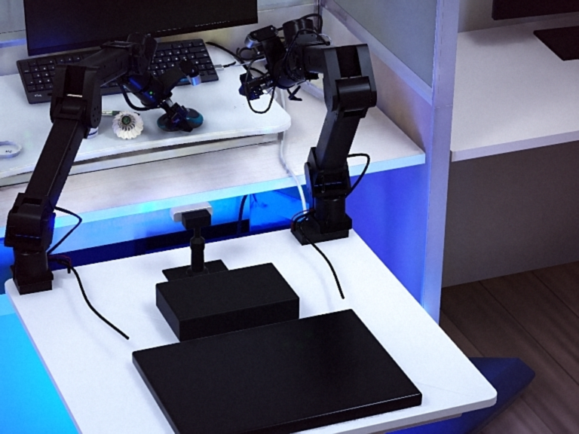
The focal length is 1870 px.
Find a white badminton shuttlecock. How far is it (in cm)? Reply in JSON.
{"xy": [129, 120], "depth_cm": 398.9}
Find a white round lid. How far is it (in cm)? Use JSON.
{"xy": [5, 147], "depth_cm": 389.7}
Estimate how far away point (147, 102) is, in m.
3.91
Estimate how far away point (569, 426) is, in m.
4.46
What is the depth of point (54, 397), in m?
3.93
